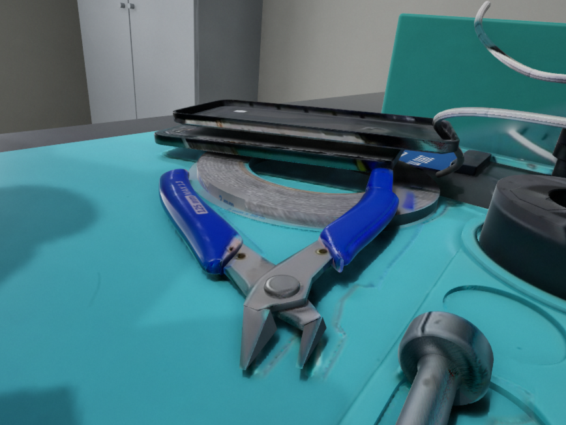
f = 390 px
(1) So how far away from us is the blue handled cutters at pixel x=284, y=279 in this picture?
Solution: 10.7 cm
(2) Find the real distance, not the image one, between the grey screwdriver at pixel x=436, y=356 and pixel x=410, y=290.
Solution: 4.8 cm
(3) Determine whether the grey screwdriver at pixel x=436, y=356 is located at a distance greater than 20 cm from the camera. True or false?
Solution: false
